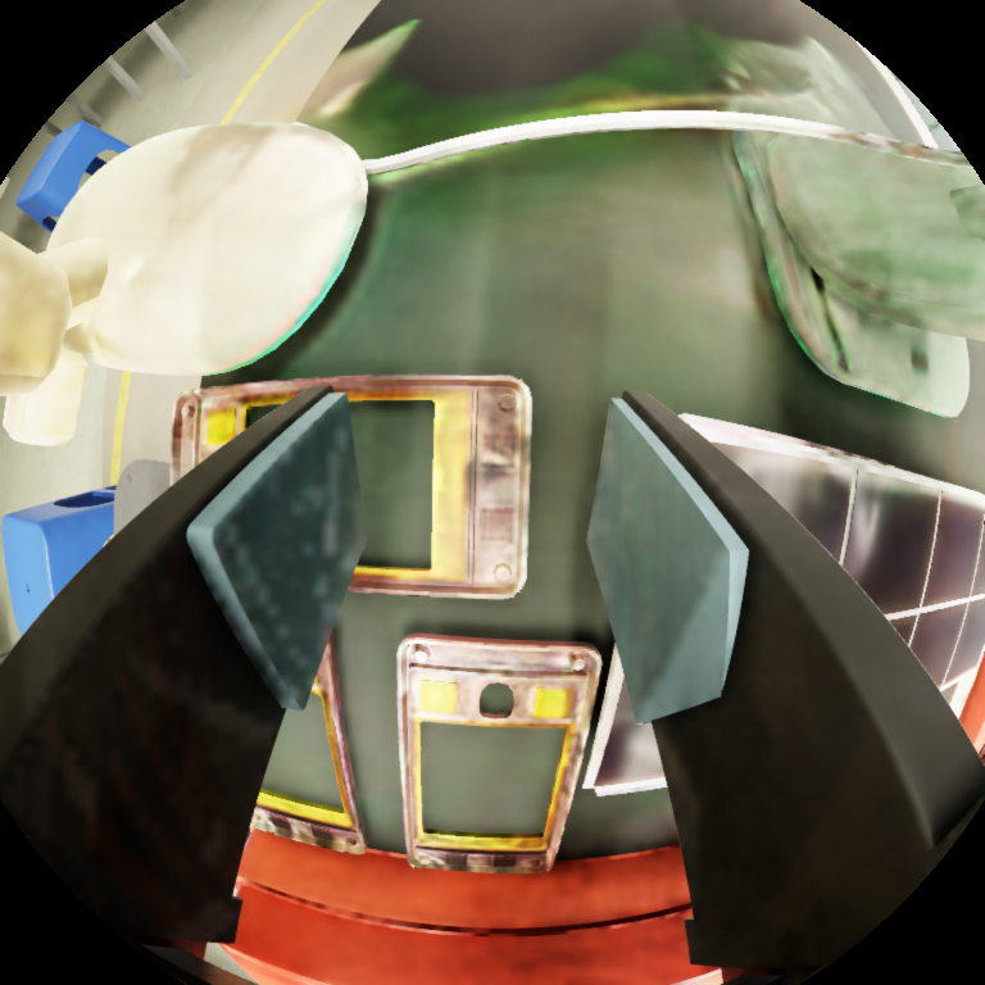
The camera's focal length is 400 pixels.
I need to move sideways to line up with the thin white strip, and the move is 2 in right.
The lateral shift required before the jaws line up with point 582,121 is 1 in right.
Reaching point 685,234 means the fingers travel 2 in right, 2 in up and 2 in forward.
In the eye-in-hand camera, the up/down gap between the gripper's aim and the thin white strip is 3 in up.
The approach-axis offset between the TCP and the thin white strip is 1 in.
To bring the tool in line with point 653,305, nudge it right.
